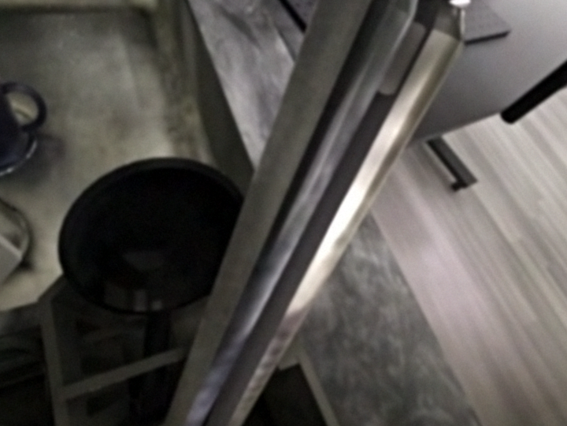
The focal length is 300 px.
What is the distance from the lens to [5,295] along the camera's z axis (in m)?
0.269

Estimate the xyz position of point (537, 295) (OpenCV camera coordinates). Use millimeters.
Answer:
(1039, 352, 1349)

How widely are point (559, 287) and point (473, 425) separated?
1592 millimetres

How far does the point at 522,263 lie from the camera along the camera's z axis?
140.8 cm

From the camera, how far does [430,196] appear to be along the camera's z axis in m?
1.439

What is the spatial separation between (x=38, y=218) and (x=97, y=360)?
0.310m

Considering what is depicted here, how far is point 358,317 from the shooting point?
220mm

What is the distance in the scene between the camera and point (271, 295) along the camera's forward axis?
0.225 ft

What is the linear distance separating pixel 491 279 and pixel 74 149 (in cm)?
151.8

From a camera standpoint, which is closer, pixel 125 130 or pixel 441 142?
pixel 125 130

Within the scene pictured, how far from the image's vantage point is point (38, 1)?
44.6 cm

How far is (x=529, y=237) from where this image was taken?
149.0 cm

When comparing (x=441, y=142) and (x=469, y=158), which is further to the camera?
(x=469, y=158)

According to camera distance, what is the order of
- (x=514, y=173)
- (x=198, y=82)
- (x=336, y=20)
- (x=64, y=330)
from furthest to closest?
(x=514, y=173)
(x=198, y=82)
(x=64, y=330)
(x=336, y=20)

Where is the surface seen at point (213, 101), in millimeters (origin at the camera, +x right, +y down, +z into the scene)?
(-82, -125, 334)

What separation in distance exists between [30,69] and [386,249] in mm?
530

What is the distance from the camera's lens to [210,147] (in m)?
0.386

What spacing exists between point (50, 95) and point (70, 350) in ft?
1.509

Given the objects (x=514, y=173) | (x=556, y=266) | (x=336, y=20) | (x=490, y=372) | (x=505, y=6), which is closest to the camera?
(x=336, y=20)

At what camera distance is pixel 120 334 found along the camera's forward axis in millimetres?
91

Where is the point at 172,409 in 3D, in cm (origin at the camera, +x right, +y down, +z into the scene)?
(-3.5, 6.2, 8.6)

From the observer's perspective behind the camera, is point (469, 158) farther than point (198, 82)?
Yes

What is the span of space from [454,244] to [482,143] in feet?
2.268
